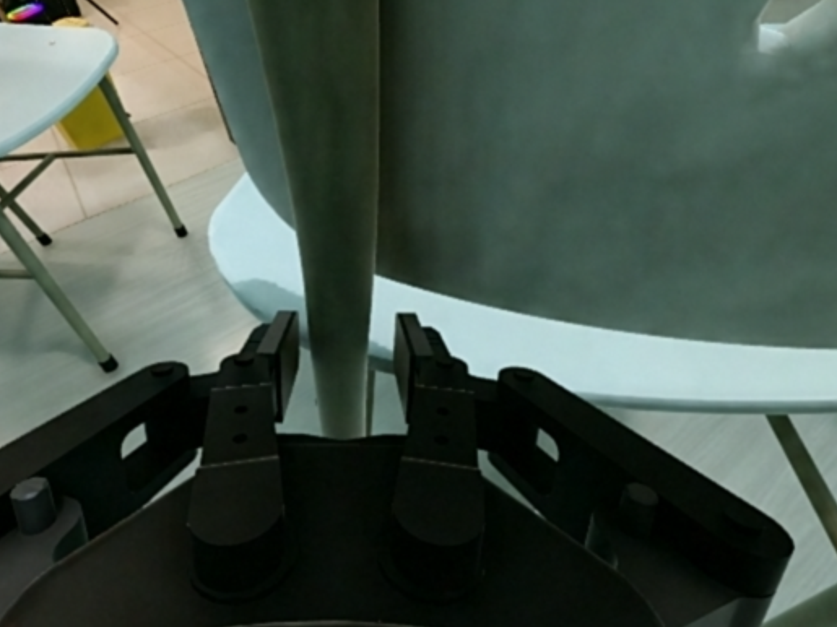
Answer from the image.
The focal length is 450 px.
how far left right up down to get on the spot at (x=789, y=364) -> right 19.1 cm / down 2.5 cm
how to center the jaws on the spot at (x=790, y=411)? left or right, up or down, how much -> right 18.2 cm / down 3.9 cm
Would you say the spot at (x=803, y=387) is less than 30 cm from the gripper's fingertips? Yes or no? -> yes
How far back from the lens is the spot at (x=789, y=364)? -> 19.3 cm
Suppose you drive the end effector forward by 4 cm. Would you still come up short of the spot at (x=790, y=411)? Yes or no? -> no
